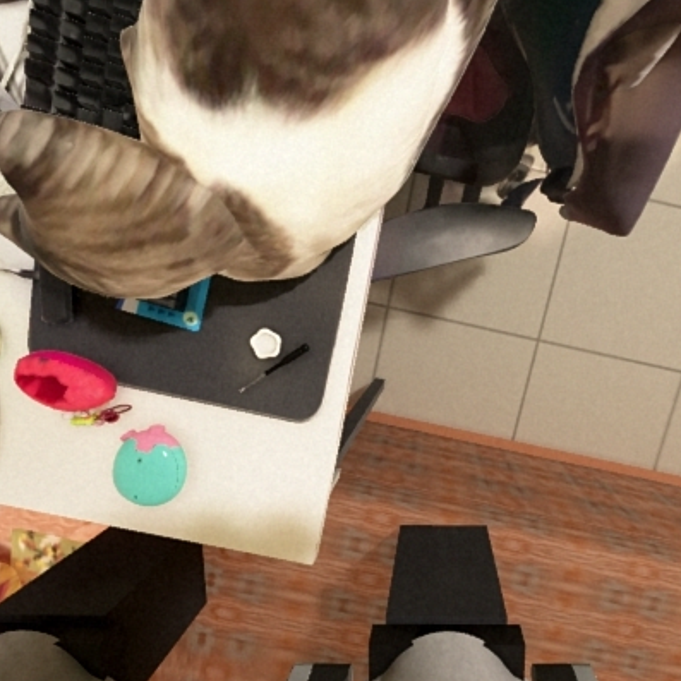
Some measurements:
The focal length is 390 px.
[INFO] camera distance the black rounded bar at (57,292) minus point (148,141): 17.5 cm
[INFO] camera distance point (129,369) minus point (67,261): 19.4 cm
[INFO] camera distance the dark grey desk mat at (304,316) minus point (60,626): -11.6 cm
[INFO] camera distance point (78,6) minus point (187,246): 13.2 cm
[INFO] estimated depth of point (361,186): 30.4 cm
